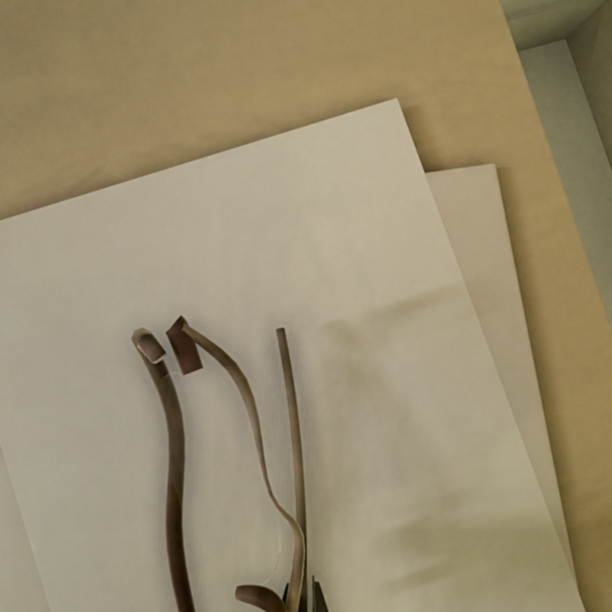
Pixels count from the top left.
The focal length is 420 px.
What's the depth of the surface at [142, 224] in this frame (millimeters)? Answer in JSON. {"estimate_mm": 118}
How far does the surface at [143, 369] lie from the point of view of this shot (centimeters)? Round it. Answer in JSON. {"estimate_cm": 12}
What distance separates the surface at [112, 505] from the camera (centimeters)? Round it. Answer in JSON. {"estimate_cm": 11}
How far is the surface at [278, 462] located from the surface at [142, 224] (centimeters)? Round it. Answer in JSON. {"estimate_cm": 8}
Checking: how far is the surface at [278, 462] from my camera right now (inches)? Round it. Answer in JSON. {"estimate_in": 5}
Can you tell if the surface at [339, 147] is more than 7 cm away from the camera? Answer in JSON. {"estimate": true}
